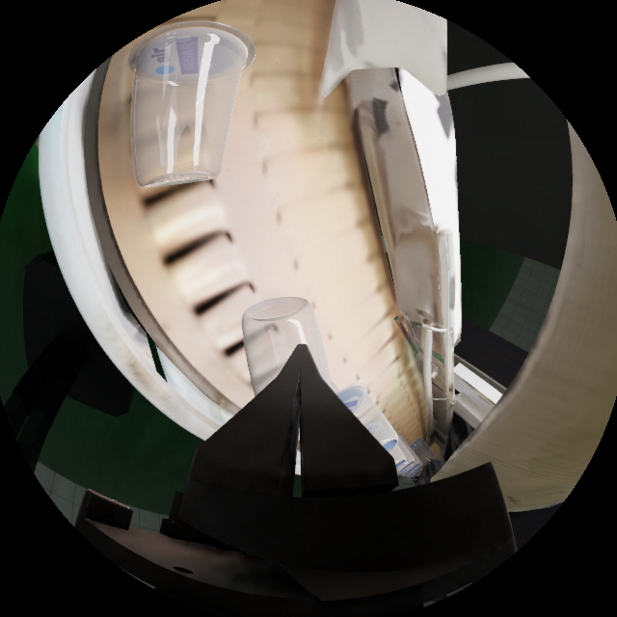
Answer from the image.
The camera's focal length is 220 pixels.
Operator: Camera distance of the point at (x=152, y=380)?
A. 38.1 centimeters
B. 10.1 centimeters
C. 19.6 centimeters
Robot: B.
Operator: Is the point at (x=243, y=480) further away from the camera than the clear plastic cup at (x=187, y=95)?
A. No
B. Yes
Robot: A.
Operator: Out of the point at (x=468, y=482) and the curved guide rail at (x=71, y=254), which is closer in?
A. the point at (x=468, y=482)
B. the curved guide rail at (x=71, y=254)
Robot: A.
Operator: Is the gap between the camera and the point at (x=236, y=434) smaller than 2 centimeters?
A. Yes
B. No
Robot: B.
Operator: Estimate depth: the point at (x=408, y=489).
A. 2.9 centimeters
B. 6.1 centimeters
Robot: A.
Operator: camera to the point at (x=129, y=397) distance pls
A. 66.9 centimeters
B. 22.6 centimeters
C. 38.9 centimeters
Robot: A.
